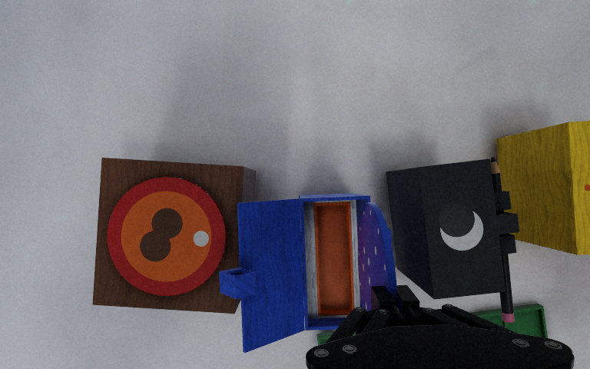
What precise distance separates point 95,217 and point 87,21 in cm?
20.3

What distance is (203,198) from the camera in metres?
0.285

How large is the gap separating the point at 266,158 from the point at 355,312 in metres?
0.240

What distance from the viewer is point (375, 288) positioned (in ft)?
0.616

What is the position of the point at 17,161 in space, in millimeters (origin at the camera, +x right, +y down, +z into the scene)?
(-287, -23, 381)

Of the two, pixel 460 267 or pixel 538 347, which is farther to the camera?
pixel 460 267

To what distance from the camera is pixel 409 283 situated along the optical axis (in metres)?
0.380

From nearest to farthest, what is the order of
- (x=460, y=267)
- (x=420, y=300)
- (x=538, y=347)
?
(x=538, y=347) → (x=460, y=267) → (x=420, y=300)

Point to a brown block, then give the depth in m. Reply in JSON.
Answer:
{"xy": [222, 177], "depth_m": 0.289}

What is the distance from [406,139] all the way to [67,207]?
14.03 inches

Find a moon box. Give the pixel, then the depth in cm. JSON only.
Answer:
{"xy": [435, 247], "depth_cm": 27.9}

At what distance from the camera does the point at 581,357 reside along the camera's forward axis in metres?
0.380

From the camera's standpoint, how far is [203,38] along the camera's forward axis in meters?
0.381

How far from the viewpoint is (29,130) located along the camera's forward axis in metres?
0.381

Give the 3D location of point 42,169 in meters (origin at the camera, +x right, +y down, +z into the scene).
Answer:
(-0.261, -0.015, 0.381)

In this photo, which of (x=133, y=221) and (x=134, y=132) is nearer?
(x=133, y=221)

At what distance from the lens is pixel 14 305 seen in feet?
1.249

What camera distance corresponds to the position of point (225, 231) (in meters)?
0.285

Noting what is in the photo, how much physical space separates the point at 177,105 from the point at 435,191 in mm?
264
